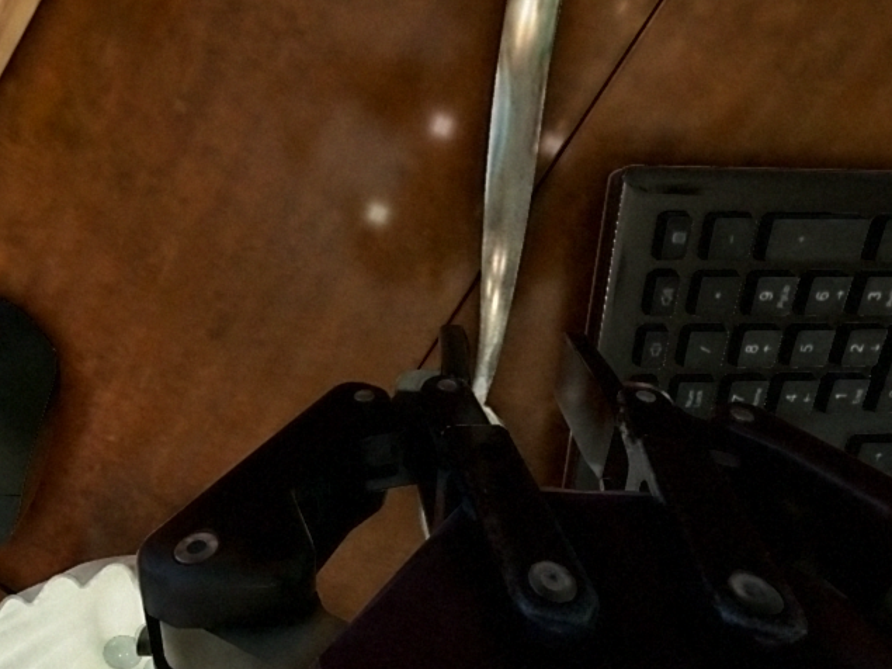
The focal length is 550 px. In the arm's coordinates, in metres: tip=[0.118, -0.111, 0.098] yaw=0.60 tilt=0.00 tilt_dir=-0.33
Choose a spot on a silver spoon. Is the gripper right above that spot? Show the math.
Silver spoon: pixel (513, 151)
Spot straight below the gripper: (497, 326)
Error right in the image ≈ 0.000 m
Error up in the image ≈ 0.060 m
Image right, in the arm's axes = (cos(yaw), sin(yaw)) = (cos(0.60), sin(0.60)) = (0.825, 0.565)
Image up, in the arm's axes = (-sin(yaw), cos(yaw)) = (-0.565, 0.825)
Move = error right × image right + error up × image up = 0.000 × (0.825, 0.565) + 0.060 × (-0.565, 0.825) = (-0.034, 0.049) m
New position = tip + move = (0.118, -0.111) + (-0.034, 0.049) = (0.084, -0.062) m
Length of the move = √((-0.034)² + 0.049²) = 0.060 m
Lined up (within 0.02 m)? 0.060 ≥ 0.02, so no
